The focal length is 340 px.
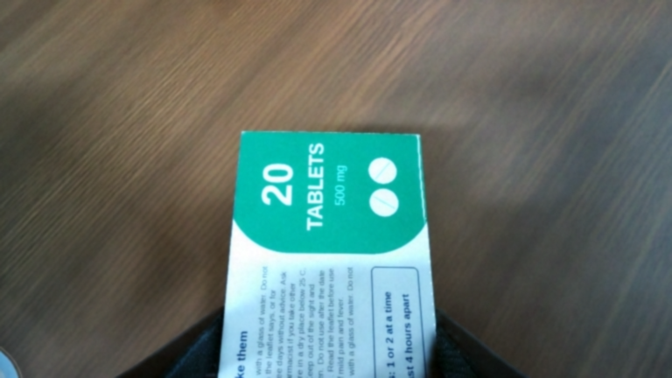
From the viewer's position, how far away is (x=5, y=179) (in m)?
0.139

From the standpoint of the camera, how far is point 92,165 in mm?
140

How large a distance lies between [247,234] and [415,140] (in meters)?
0.052

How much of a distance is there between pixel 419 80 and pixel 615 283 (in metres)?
0.110

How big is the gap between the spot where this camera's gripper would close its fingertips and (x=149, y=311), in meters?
0.074

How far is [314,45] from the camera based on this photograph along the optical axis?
155mm

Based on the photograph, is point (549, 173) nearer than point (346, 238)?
No

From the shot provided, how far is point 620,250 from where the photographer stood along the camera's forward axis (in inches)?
5.18

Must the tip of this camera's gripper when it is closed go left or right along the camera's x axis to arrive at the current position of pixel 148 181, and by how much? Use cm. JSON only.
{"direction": "left", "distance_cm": 7.4}

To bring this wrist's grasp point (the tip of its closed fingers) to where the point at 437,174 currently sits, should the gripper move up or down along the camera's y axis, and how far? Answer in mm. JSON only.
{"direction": "up", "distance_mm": 45}

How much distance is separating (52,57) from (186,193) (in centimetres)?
9.2

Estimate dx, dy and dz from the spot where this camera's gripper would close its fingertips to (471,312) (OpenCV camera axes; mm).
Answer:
(52, 7, 30)

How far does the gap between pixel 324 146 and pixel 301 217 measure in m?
0.021

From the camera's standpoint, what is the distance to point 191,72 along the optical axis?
0.151m

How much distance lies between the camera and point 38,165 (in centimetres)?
14.0

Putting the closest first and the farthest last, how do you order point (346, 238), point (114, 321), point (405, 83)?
1. point (346, 238)
2. point (114, 321)
3. point (405, 83)

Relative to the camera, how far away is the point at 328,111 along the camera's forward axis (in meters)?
0.147

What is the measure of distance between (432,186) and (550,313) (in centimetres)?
6.3

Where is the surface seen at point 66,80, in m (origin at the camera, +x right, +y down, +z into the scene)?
(-0.118, -0.048, 0.150)

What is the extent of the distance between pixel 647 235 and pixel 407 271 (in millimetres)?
116

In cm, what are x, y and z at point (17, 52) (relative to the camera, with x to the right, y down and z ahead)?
(-14.3, -6.2, 15.4)

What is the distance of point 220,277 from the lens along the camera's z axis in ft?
0.423

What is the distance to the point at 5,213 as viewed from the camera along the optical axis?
13.5 centimetres

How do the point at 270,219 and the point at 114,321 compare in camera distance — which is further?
the point at 114,321

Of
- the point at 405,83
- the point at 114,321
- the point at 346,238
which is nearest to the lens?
the point at 346,238

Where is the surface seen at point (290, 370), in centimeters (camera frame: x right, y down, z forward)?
(-1.0, 4.0, 7.5)

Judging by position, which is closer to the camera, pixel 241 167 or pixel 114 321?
pixel 241 167
